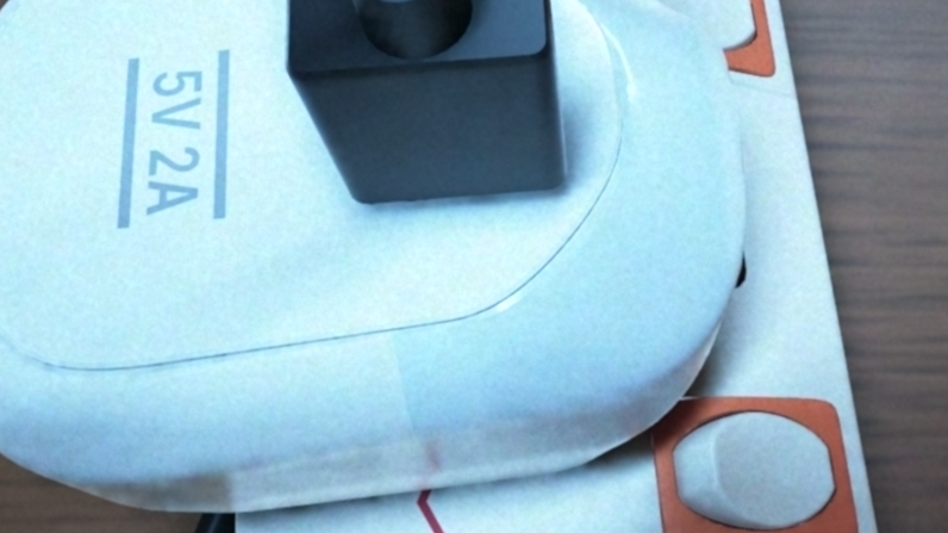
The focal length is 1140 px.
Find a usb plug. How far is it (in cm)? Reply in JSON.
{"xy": [424, 84], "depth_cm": 6.8}
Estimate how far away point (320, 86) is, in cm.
6.8
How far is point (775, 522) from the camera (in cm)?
10.9
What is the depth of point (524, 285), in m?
0.083
